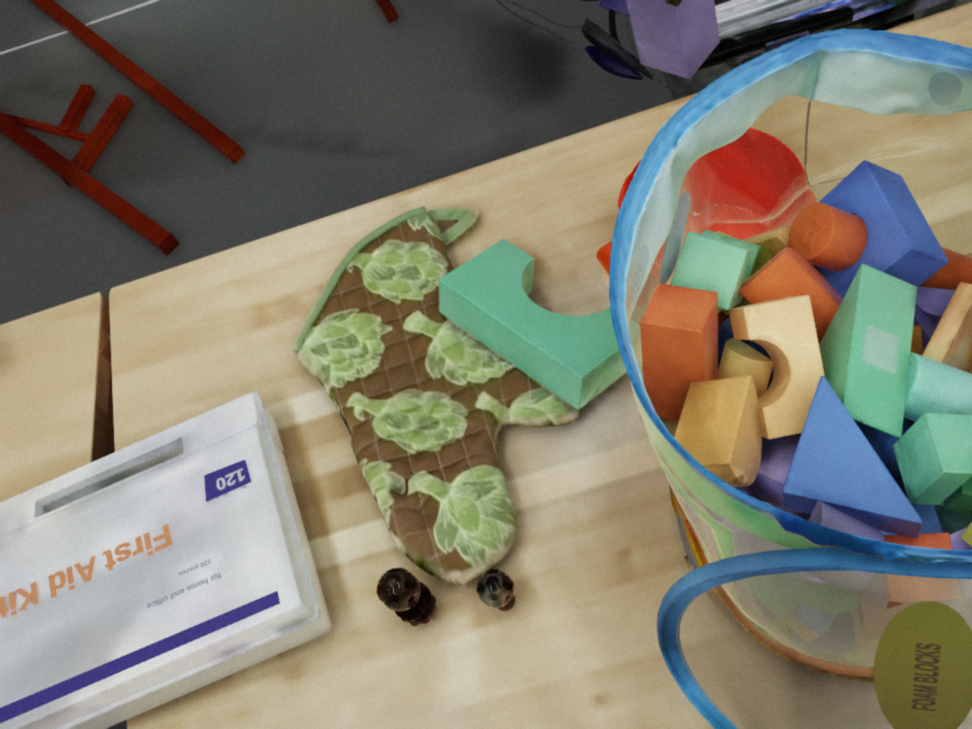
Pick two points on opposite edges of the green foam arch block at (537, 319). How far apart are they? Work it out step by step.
True span ≈ 15.7 cm
Edges: (460, 265), (620, 377)
Span in the image = √((620 − 460)² + (377 − 265)²) = 195 px
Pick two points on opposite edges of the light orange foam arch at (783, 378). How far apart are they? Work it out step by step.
True span ≈ 7.6 cm
Edges: (768, 300), (795, 434)
Span in the image = √((795 − 768)² + (434 − 300)²) = 137 px
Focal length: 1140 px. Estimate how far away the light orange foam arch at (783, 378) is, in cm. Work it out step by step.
Distance = focal length × true span ÷ span in the image = 1140 × 7.6 ÷ 137 = 63.2 cm
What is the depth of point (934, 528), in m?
0.622
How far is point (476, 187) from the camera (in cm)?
101.0
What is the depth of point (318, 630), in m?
0.825
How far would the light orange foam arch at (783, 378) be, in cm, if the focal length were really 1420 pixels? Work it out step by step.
Distance = focal length × true span ÷ span in the image = 1420 × 7.6 ÷ 137 = 78.8 cm
